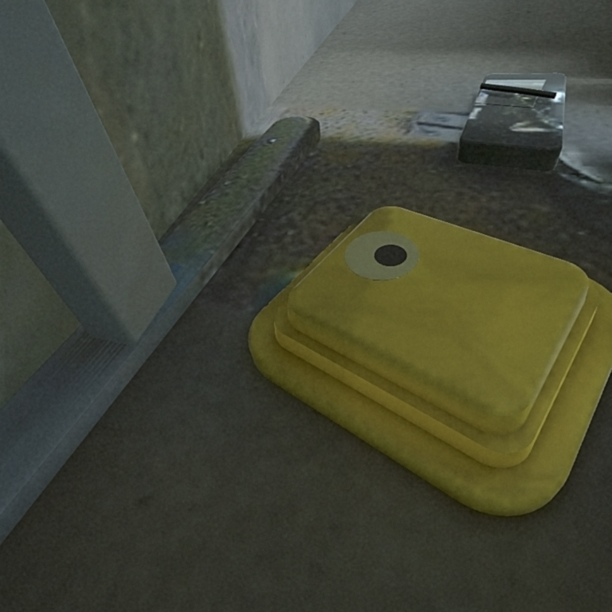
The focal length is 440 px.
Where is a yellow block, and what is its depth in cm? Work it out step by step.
Location: (497, 357)
Edge pixels: (318, 255), (587, 428)
Apparent span = √((587 - 318)² + (428 - 255)²) = 320 px
Physical span ≈ 23.7 cm
Distance from the camera = focal length × physical span / apparent span = 440 × 23.7 / 320 = 32.6 cm
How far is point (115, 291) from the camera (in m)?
0.345
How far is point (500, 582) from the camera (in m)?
0.262
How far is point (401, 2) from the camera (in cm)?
105.7
